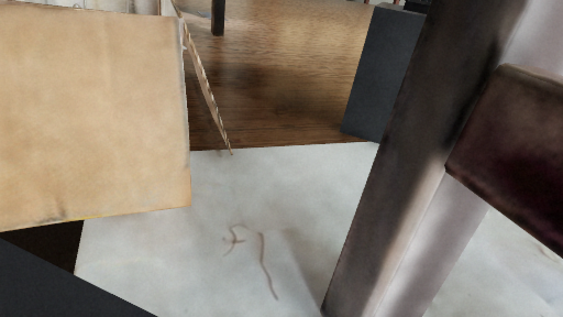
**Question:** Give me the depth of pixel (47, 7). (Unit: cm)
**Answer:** The picture puts pixel (47, 7) at a depth of 22.7 centimetres.

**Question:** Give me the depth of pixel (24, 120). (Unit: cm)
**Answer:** The picture puts pixel (24, 120) at a depth of 21.6 centimetres.

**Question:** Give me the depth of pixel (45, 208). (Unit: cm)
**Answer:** The picture puts pixel (45, 208) at a depth of 21.8 centimetres.

